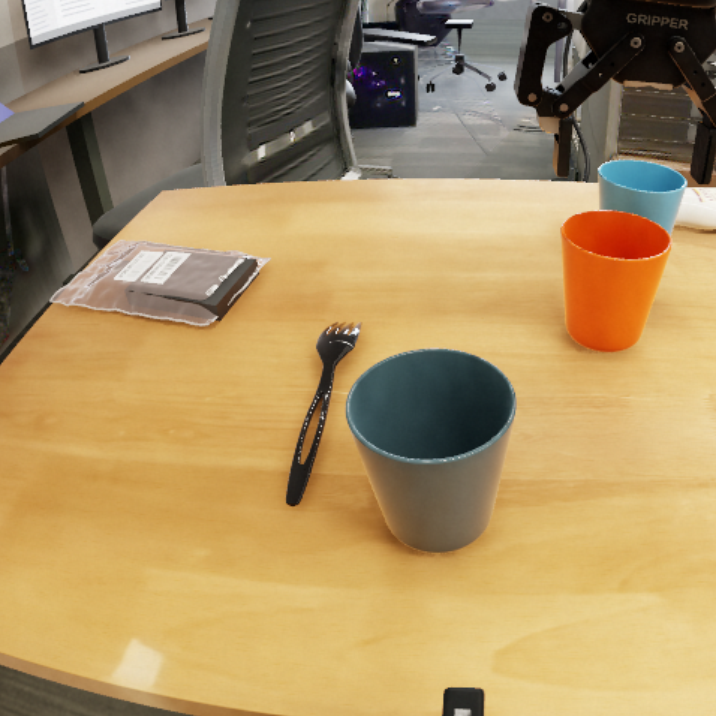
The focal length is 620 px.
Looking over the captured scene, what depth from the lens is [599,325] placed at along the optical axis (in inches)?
15.65

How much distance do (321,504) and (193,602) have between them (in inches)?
3.56

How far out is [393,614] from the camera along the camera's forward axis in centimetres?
28.3

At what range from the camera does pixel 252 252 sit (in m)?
0.598

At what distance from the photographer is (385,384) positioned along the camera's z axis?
0.307 meters

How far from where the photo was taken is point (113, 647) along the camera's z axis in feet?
0.930

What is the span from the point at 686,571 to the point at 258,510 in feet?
0.769

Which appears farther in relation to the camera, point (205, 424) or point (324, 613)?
point (205, 424)

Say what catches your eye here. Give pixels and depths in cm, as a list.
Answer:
- orange cup (602,292): 37.8 cm
- white bottle (704,204): 53.1 cm
- clear plastic bag (196,280): 53.0 cm
- dark blue cup (445,483): 25.6 cm
- black fork (325,346): 43.4 cm

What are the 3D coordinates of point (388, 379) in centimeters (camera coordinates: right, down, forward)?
(1.5, 1.1, 30.8)

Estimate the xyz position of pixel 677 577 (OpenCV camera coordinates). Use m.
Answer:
(0.156, 0.112, 0.269)

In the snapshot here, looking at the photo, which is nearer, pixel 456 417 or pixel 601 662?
pixel 601 662

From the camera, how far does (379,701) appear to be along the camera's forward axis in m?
0.248

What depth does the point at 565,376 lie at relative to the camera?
40.2 cm

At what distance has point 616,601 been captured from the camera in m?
0.266

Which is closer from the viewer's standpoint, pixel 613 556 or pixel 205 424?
pixel 613 556

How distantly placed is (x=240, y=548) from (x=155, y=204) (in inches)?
21.29

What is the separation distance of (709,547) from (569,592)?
82mm
